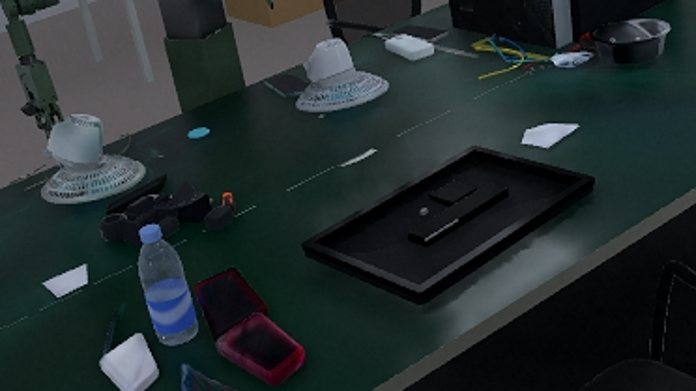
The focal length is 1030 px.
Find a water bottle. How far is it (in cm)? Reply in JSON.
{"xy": [173, 285], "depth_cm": 158.4}
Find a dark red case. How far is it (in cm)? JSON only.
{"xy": [264, 358], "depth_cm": 151.8}
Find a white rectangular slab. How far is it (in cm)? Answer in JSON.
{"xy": [133, 360], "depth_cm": 158.3}
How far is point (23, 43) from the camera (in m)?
2.243
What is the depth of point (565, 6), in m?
2.489
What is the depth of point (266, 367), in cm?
149.6
